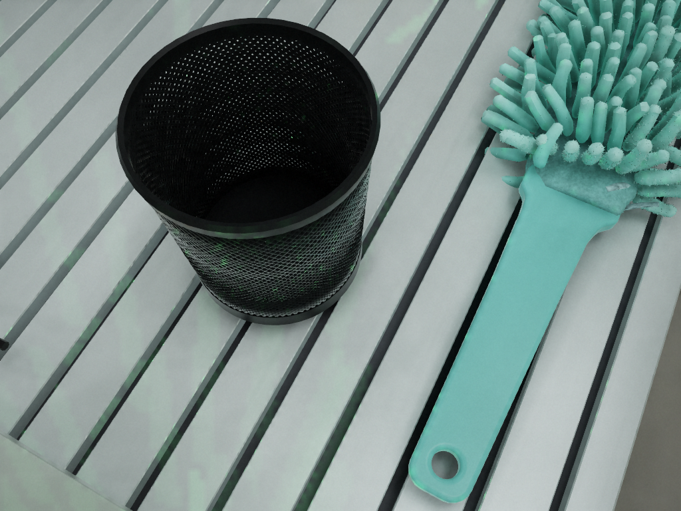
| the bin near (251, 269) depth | 208 millimeters |
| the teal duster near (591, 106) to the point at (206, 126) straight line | 165 millimeters |
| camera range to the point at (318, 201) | 181 millimeters |
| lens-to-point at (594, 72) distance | 283 millimeters |
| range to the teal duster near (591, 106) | 261 millimeters |
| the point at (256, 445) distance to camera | 253 millimeters |
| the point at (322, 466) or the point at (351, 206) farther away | the point at (322, 466) |
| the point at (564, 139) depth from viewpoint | 284 millimeters |
